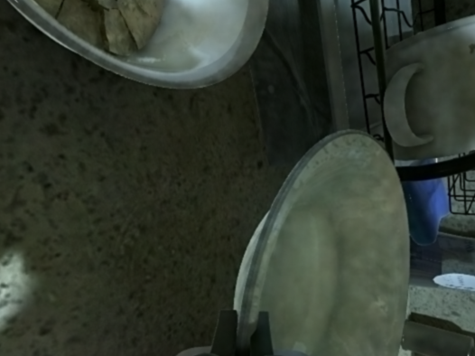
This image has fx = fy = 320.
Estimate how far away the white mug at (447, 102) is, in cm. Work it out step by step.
Actual size ≈ 10.2 cm
Edges: (429, 29), (460, 153)
Size in pixels = √((460 - 429)² + (153 - 29)²) = 128 px
Depth = focal length × actual size / size in pixels = 320 × 10.2 / 128 = 25.5 cm
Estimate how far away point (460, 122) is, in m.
0.256
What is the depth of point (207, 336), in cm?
23.9
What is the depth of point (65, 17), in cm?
13.8
